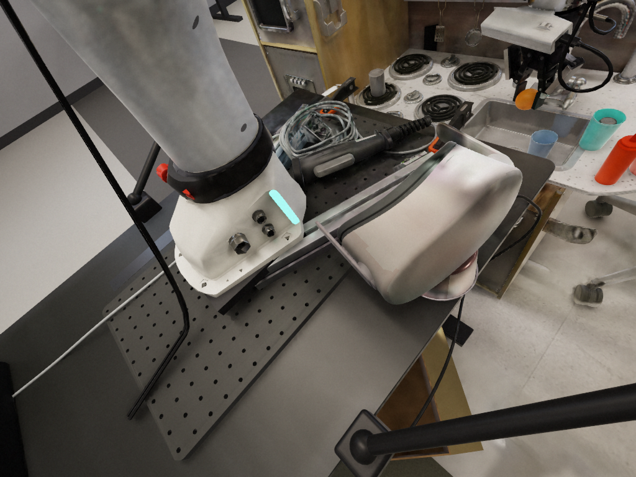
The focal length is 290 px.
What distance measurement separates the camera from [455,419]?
0.218m

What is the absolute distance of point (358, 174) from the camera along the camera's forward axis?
51.4cm

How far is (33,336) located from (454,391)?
96.7cm

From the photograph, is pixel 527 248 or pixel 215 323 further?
pixel 527 248

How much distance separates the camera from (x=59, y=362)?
1.574 ft

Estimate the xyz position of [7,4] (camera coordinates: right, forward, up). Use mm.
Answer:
(-211, 198, 159)

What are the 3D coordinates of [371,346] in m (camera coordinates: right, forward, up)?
(0.067, 0.362, -0.134)

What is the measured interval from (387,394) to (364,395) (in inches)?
1.03

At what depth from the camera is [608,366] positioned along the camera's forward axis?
32.60 inches

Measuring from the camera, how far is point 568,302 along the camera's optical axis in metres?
0.942

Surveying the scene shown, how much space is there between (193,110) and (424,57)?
0.905 metres

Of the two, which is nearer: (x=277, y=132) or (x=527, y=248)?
(x=277, y=132)

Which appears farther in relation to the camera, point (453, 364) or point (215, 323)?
point (453, 364)

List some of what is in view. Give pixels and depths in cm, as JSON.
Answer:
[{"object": "dark grey cylindrical handle", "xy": [342, 151], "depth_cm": 49.9}, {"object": "headset", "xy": [461, 199], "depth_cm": 25.3}, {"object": "teal cup", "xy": [595, 138], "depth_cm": 56.2}, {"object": "coiled grey cable", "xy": [285, 142], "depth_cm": 54.2}, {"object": "grey chair", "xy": [594, 299], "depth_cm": 88.2}, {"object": "orange ball", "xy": [525, 104], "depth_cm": 59.2}]

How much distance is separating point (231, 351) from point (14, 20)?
373 mm

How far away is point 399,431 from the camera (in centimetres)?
24.7

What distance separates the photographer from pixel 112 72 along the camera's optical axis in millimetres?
222

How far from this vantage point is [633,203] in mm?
939
